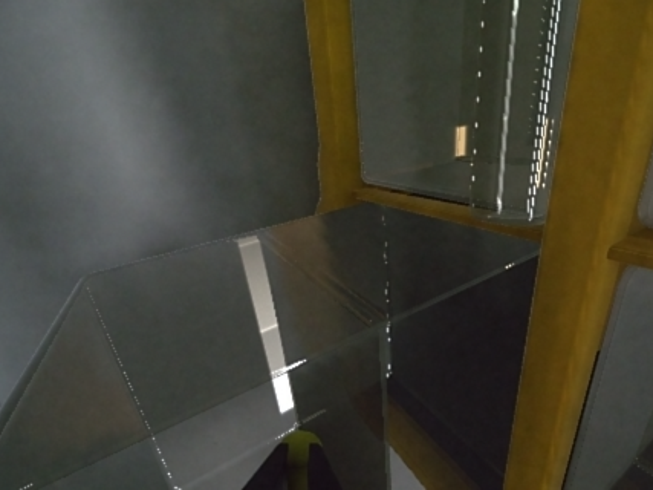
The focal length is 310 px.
The depth of the spot at pixel (314, 150) is 15.5 cm.
From the camera's viewpoint, the farther of the spot at pixel (262, 23) and the spot at pixel (569, 89) is the spot at pixel (262, 23).
Of the spot at pixel (329, 153) and the spot at pixel (529, 441), the camera is farther from the spot at pixel (329, 153).
As far as I can tell, the spot at pixel (52, 222) is 11.1 cm from the camera.
Looking through the camera, the spot at pixel (326, 9) is about 11.6 cm away.
